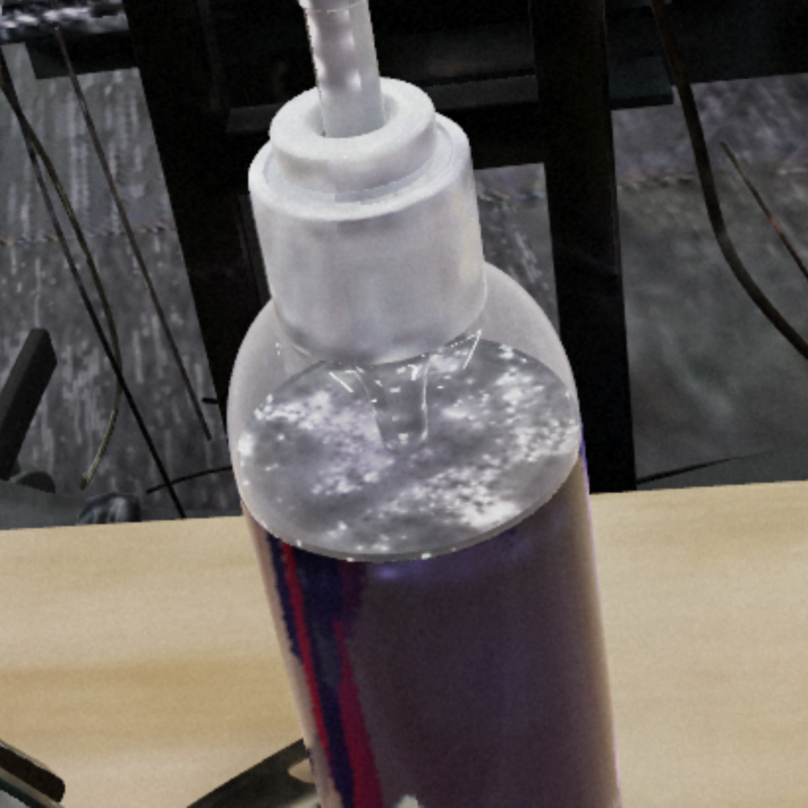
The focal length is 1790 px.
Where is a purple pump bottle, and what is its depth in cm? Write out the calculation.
Location: (426, 558)
Opposite edges: (258, 567), (592, 530)
Size in the image = sqrt((592 - 258)^2 + (567 - 530)^2) = 336 px
Real size ≈ 4.5 cm
Distance from the camera = focal length * real size / size in the image = 1790 * 4.5 / 336 = 24.0 cm
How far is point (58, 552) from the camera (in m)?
0.439
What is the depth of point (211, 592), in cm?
42.0
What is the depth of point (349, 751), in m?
0.250
